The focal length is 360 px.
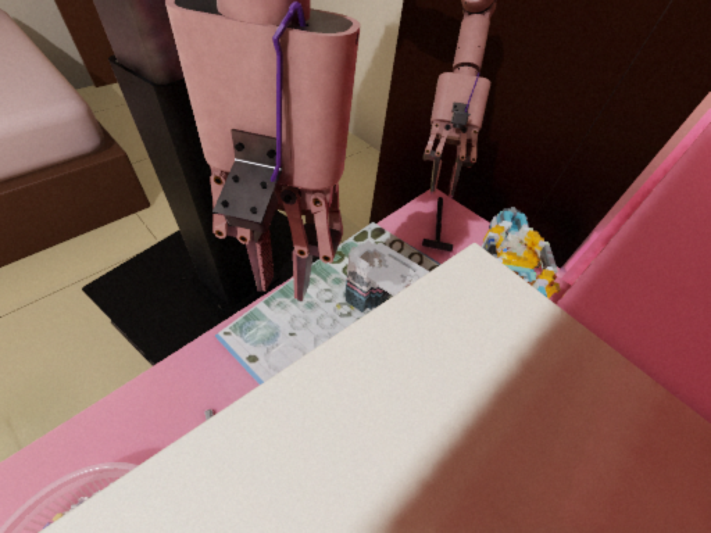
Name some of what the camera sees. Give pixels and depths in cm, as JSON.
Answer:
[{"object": "small black hammer", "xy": [449, 246], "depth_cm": 60.0}]

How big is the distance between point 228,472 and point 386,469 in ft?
0.17

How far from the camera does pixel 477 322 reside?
0.537 feet

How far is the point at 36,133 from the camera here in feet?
3.90

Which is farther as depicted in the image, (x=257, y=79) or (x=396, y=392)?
(x=257, y=79)

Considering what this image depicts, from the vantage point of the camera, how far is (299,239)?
24.5 centimetres

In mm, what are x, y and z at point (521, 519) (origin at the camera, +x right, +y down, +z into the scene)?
(54, 83, 116)

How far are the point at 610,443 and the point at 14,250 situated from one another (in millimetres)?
1819

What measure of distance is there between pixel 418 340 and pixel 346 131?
4.74 inches

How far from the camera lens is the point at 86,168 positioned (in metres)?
1.33

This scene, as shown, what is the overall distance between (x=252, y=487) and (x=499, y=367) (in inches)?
4.13

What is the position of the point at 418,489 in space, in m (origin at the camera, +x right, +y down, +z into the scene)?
(0.021, 0.075, 0.120)

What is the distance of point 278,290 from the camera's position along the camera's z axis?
1.726 ft

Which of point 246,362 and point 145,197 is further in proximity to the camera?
point 145,197

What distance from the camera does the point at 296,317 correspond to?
502 mm

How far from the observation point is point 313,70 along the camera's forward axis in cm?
16.0

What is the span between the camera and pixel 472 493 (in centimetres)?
12.0

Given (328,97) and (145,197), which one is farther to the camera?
(145,197)
